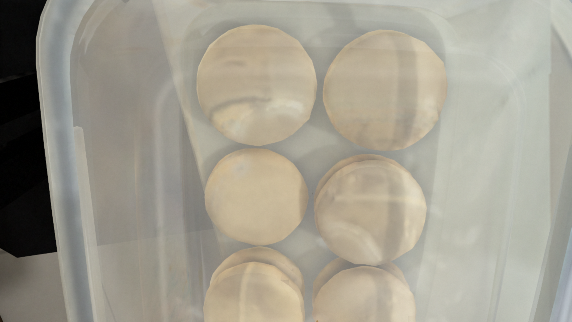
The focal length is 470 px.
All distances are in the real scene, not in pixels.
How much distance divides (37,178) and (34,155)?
0.107 feet

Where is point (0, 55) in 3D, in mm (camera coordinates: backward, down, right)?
(-862, -194, -523)

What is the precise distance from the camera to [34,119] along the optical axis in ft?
2.953

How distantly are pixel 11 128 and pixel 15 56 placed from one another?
0.141 m

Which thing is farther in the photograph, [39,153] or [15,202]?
[15,202]

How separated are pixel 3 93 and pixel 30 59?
279 mm

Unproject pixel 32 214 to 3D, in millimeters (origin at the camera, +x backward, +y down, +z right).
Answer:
(-968, 111, -522)

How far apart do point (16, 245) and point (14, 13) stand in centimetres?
47.5

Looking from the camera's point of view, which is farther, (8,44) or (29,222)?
(29,222)

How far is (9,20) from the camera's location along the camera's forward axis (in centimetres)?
84.1

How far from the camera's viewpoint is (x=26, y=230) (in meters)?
0.980

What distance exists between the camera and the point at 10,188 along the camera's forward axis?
0.604m

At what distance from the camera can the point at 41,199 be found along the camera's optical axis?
95.5 centimetres

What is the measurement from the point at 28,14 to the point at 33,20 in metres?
0.012

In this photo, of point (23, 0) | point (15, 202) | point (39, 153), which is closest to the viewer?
point (39, 153)

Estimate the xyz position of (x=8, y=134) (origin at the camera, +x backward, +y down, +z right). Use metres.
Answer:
(-0.912, -0.052, -0.538)

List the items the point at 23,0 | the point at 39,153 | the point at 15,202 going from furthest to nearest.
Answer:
the point at 15,202, the point at 23,0, the point at 39,153

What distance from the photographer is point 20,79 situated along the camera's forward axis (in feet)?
2.162

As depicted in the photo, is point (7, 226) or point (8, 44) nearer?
point (8, 44)

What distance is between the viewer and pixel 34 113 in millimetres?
896

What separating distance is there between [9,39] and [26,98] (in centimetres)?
26.4

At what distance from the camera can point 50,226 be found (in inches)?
38.39

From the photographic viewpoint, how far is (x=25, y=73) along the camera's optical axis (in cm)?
74.8
